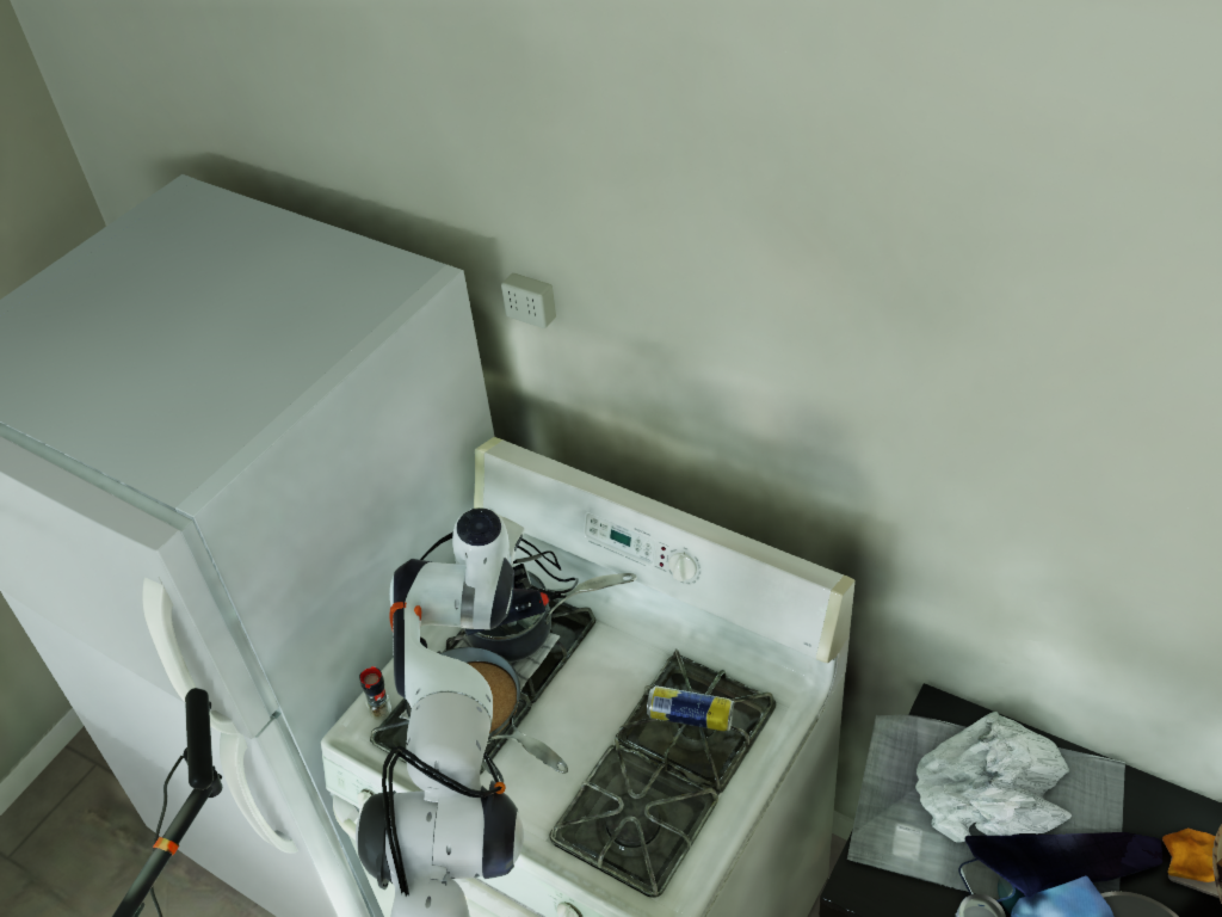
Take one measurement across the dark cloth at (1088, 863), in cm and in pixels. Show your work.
Physical size ≈ 31.0 cm
Edges: (986, 866), (1162, 862)
Apparent size = sqrt((1162 - 986)^2 + (866 - 862)^2) = 176 px
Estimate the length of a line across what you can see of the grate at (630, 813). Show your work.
Physical size ≈ 21.6 cm
Edges: (581, 786), (689, 847)
Apparent size = sqrt((689 - 581)^2 + (847 - 786)^2) = 124 px
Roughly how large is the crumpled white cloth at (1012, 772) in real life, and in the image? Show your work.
Physical size ≈ 28.2 cm
Edges: (917, 783), (1067, 767)
Apparent size = sqrt((1067 - 917)^2 + (783 - 767)^2) = 151 px
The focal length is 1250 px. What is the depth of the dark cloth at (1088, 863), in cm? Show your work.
Distance from the camera = focal length * physical size / apparent size = 1250 * 31.0 / 176 = 220.2 cm
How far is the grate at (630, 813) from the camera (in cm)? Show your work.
Distance from the camera = focal length * physical size / apparent size = 1250 * 21.6 / 124 = 217.7 cm
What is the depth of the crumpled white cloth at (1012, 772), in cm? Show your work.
Distance from the camera = focal length * physical size / apparent size = 1250 * 28.2 / 151 = 233.4 cm
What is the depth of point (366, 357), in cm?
207.5
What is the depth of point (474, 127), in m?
2.147
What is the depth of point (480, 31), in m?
2.000
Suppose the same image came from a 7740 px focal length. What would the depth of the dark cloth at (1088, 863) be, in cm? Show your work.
Distance from the camera = focal length * physical size / apparent size = 7740 * 31.0 / 176 = 1363.3 cm
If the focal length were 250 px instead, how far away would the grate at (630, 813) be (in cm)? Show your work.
Distance from the camera = focal length * physical size / apparent size = 250 * 21.6 / 124 = 43.5 cm
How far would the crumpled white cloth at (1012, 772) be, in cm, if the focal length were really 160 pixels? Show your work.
Distance from the camera = focal length * physical size / apparent size = 160 * 28.2 / 151 = 29.9 cm
